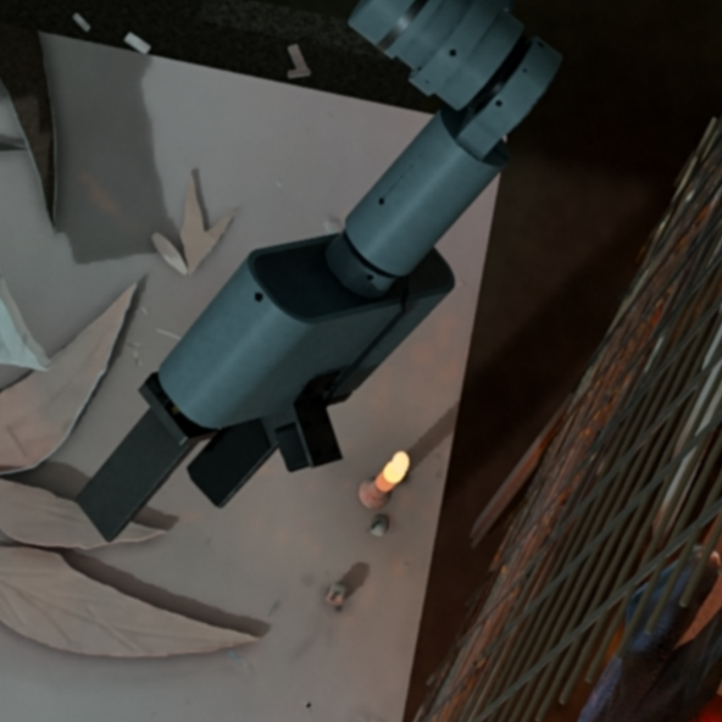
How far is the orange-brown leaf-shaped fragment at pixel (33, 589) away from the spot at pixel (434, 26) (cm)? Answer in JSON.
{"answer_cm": 56}
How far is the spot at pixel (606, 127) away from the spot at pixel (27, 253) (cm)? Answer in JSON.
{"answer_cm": 95}
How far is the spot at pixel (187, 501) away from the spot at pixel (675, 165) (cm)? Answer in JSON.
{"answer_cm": 98}
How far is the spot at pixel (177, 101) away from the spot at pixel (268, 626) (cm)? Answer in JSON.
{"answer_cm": 34}
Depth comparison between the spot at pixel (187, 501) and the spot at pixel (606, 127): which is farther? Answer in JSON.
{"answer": "spot at pixel (606, 127)"}
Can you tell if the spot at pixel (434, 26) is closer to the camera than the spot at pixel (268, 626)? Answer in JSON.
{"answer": true}
